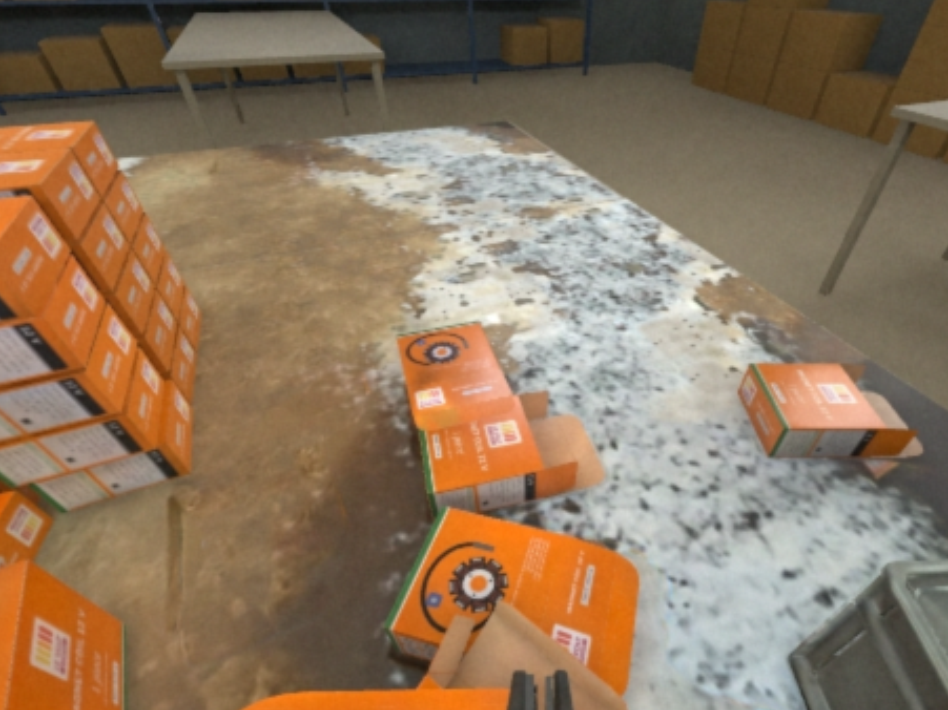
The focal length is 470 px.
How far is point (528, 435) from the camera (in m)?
0.460
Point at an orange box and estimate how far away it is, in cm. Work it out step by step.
Location: (455, 381)
Endpoints: (405, 384), (497, 365)
Size in the image = √((497 − 405)² + (384 − 365)²) = 94 px
Actual size ≈ 10.3 cm
Depth = focal length × actual size ÷ size in the image = 470 × 10.3 ÷ 94 = 51.5 cm
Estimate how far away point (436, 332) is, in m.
0.581
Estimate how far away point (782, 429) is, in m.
0.476
